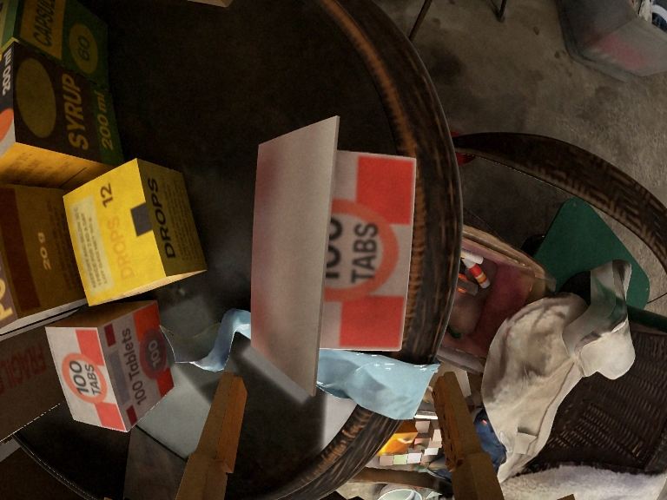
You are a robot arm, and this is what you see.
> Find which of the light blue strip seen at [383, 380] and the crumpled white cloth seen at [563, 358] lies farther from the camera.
The crumpled white cloth, by depth.
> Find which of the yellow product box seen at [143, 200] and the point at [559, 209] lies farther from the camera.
The point at [559, 209], by depth.
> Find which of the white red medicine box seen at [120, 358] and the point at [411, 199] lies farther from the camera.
The white red medicine box seen at [120, 358], by depth.
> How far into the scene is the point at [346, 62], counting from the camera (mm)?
It's about 267 millimeters away.
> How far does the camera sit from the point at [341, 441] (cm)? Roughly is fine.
That's 28 centimeters.
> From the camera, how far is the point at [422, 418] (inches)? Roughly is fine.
Roughly 18 inches.
